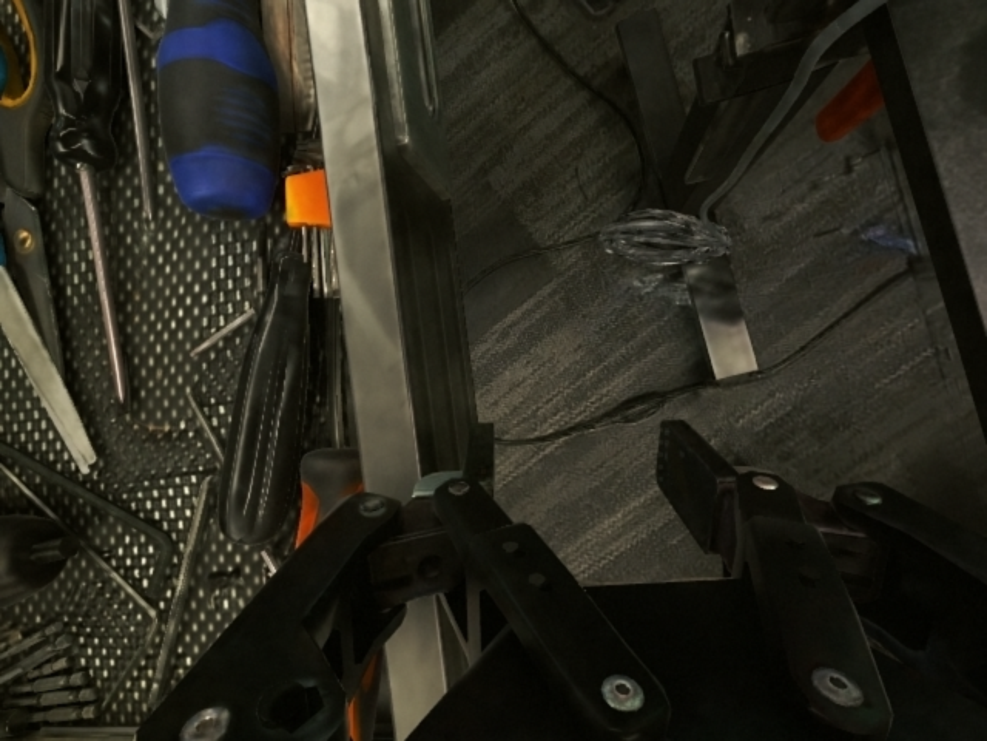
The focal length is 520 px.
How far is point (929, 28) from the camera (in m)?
0.162
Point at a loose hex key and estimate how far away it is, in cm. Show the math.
Location: (202, 502)
Edges: (150, 706), (212, 475)
Span in the image = √((212 − 150)² + (706 − 475)²) = 239 px
Physical span ≈ 10.0 cm
Distance = focal length × physical span / span in the image = 520 × 10.0 / 239 = 21.8 cm
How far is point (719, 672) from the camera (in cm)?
6.9
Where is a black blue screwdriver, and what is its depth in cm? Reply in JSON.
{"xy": [199, 118], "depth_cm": 16.8}
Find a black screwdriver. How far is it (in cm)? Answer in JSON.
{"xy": [88, 47], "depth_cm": 19.5}
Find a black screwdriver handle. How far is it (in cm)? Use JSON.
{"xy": [259, 516], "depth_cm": 18.3}
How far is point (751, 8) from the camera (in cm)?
20.2
